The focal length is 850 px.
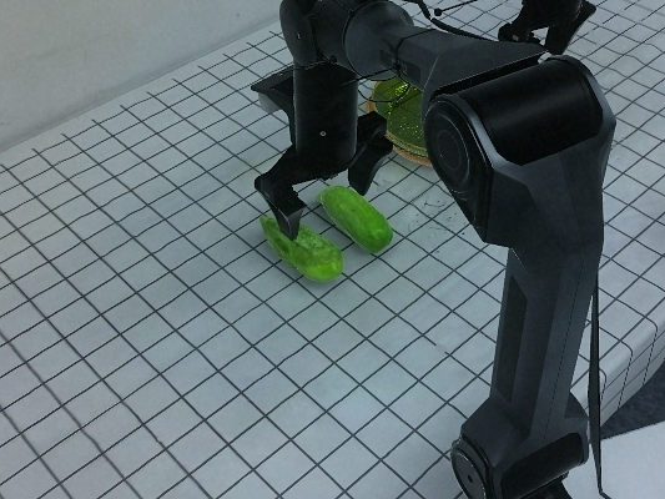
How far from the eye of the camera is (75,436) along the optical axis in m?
0.857

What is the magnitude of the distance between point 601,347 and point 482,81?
0.456m

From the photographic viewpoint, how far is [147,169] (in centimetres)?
115.0

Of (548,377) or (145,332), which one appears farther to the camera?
(145,332)

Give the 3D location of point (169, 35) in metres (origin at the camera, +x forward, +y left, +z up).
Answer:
(1.289, 0.245, 0.321)

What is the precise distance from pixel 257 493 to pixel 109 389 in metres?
0.206

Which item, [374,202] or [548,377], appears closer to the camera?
[548,377]

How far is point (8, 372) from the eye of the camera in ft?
3.019

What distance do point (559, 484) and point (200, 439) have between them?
1.173 feet

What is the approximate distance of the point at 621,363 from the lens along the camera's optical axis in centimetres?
89.2

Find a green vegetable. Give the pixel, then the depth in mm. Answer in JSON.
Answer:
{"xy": [336, 203], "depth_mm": 1022}

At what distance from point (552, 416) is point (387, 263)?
42.1 centimetres

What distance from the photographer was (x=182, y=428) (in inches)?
33.82

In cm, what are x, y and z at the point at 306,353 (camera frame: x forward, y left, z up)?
(91.7, 2.8, -11.2)

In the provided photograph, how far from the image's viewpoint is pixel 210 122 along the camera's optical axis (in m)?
1.218

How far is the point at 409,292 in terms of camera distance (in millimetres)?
970

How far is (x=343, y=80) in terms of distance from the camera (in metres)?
0.725

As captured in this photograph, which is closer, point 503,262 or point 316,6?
point 316,6
